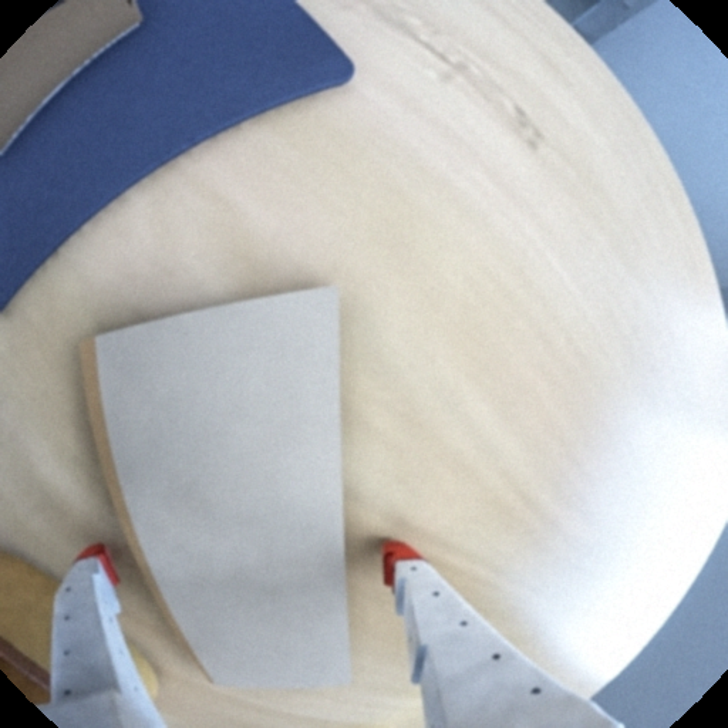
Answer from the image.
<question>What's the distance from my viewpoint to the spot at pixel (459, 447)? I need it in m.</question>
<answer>0.083 metres</answer>
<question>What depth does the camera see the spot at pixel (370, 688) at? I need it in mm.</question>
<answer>91 millimetres</answer>
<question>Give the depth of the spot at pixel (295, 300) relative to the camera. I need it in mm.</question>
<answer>63 millimetres</answer>
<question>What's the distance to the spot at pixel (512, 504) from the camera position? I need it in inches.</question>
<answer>3.6 inches</answer>
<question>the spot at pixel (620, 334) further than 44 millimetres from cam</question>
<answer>Yes</answer>
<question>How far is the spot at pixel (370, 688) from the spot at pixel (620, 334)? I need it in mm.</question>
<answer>176 millimetres</answer>
